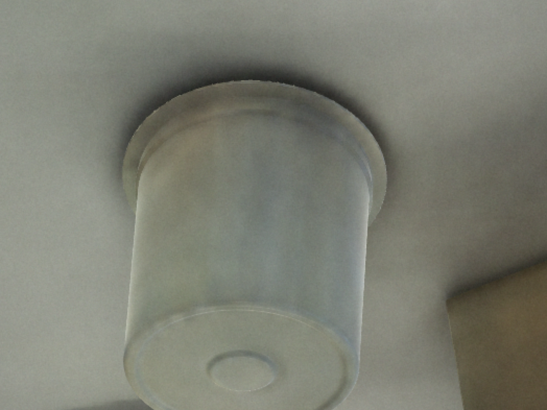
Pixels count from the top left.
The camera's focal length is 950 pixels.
Tell me the distance from the viewpoint to the coffee pod at (280, 185).
15.2 cm
Which is the closer of the two, the surface at (365, 117) or the surface at (387, 383)?
The surface at (365, 117)
Camera-to-surface at (56, 323) range?
21.8 cm
